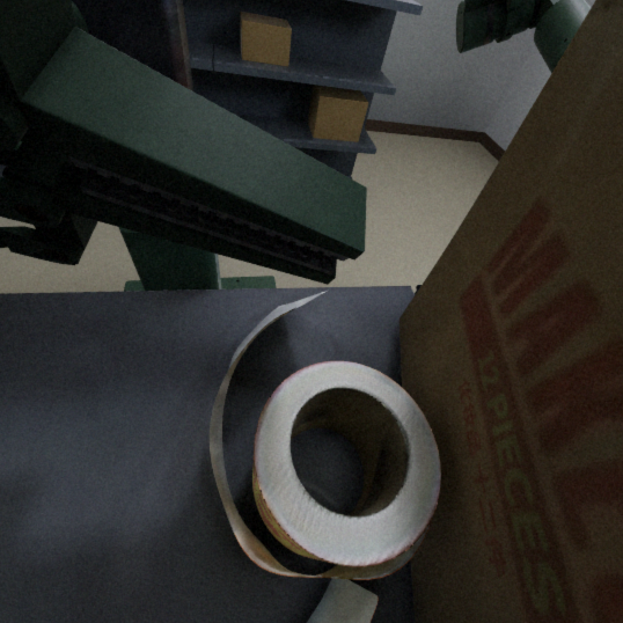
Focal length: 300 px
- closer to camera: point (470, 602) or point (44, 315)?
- Point (470, 602).
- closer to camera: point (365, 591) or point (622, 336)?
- Point (622, 336).
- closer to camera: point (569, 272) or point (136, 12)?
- Point (569, 272).
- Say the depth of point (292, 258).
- 0.088 m.
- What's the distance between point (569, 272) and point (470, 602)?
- 0.101 m.
